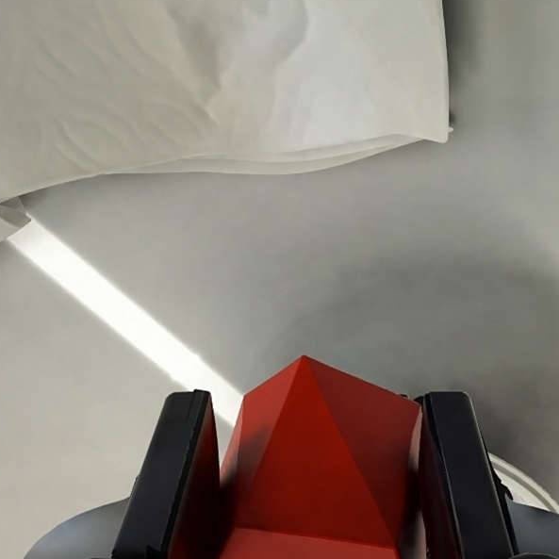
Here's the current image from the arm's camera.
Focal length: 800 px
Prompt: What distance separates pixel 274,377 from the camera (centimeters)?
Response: It's roughly 14.5 cm from the lens.

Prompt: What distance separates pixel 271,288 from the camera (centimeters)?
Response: It's roughly 30.4 cm from the lens.

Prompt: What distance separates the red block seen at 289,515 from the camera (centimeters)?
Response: It's roughly 11.3 cm from the lens.

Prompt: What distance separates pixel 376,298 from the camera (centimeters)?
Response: It's roughly 30.1 cm from the lens.

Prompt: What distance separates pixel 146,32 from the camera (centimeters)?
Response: It's roughly 25.5 cm from the lens.

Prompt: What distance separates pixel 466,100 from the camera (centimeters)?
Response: It's roughly 26.2 cm from the lens.

